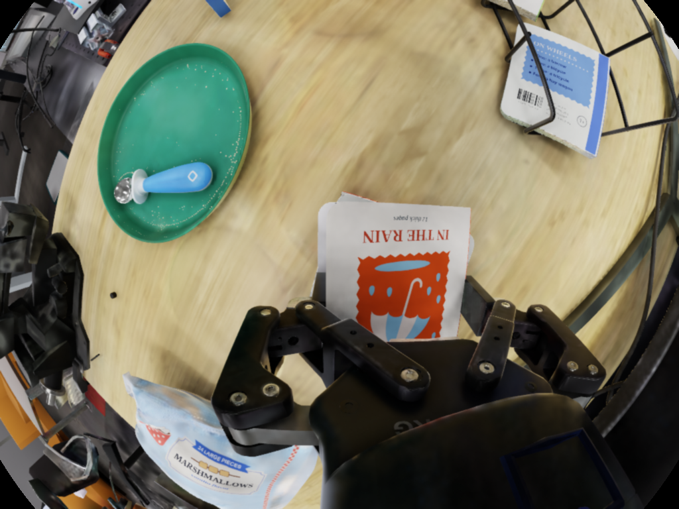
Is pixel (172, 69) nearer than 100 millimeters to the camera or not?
no
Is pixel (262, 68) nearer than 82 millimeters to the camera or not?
no
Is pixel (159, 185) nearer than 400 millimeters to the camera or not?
yes
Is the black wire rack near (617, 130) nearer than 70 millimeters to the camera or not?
no
